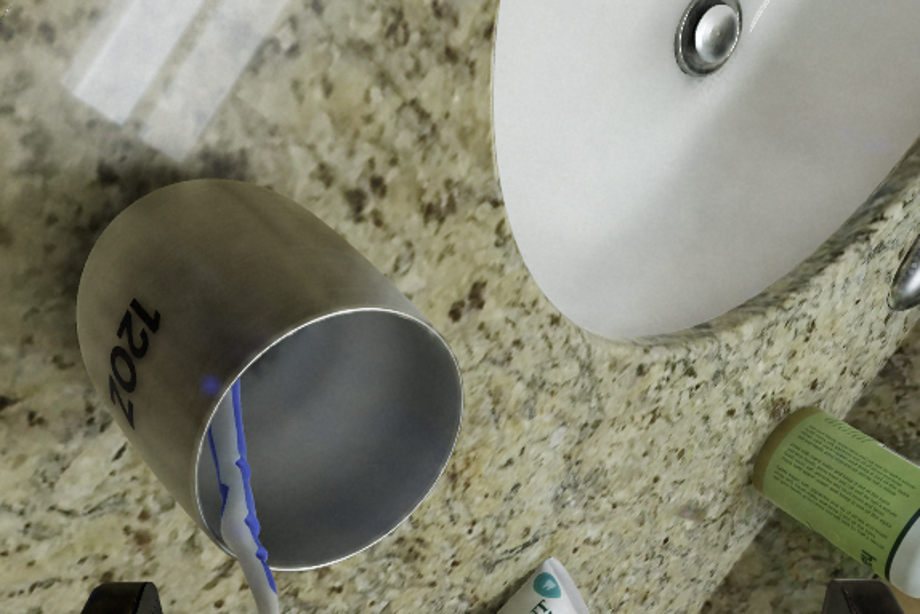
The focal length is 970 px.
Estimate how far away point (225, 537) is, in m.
0.23
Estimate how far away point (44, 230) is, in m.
0.29
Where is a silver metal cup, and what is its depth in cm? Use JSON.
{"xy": [356, 353], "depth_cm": 31.5}
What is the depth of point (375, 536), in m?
0.27
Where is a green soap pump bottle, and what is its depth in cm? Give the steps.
Position in the image: (919, 525)
Edges: (839, 548), (900, 455)
Span in the image = √((900 − 839)² + (548 − 455)²) = 111 px
Actual span ≈ 6.5 cm
Distance = focal length × actual span / span in the image = 970 × 6.5 / 111 = 56.8 cm
